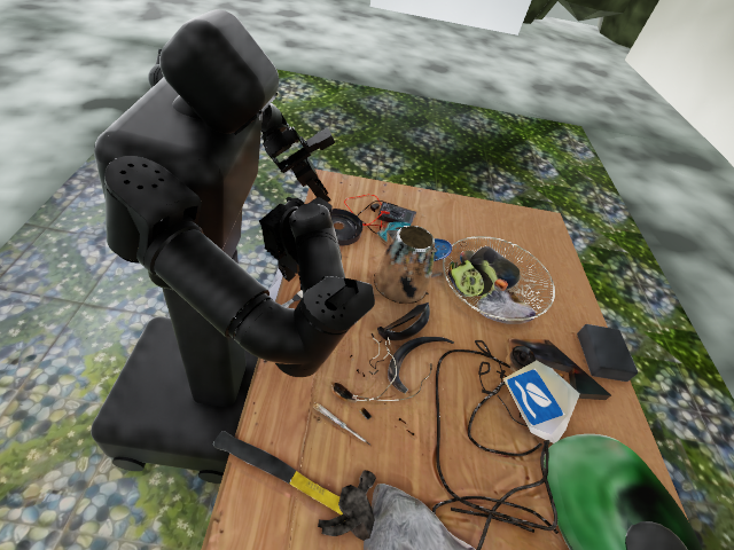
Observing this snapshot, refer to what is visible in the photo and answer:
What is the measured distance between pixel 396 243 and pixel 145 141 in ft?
2.099

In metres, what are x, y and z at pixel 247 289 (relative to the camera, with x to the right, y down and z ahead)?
(-0.158, 0.019, 0.541)

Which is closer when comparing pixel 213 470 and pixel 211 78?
pixel 211 78

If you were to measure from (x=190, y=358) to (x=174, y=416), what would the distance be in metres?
0.286

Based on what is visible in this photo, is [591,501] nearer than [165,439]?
Yes

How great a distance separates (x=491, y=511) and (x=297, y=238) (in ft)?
2.073

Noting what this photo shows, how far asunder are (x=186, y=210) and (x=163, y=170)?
63 mm

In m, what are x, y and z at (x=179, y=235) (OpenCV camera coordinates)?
(-0.253, -0.053, 0.550)

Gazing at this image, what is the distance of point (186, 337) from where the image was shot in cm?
104.9

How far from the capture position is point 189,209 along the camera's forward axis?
1.905 ft

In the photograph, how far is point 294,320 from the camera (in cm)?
54.8

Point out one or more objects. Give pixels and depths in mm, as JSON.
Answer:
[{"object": "black handle", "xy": [426, 308], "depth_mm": 1136}, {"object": "dark box", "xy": [609, 346], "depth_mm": 1119}, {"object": "hammer", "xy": [351, 520], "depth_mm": 747}]

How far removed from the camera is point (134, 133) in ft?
2.005

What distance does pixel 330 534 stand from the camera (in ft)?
2.378

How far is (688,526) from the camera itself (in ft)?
2.719

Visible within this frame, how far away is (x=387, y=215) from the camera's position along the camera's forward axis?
4.562 ft

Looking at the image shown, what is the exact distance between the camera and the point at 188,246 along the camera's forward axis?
0.545 metres

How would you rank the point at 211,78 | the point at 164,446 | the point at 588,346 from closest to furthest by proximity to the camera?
the point at 211,78, the point at 588,346, the point at 164,446
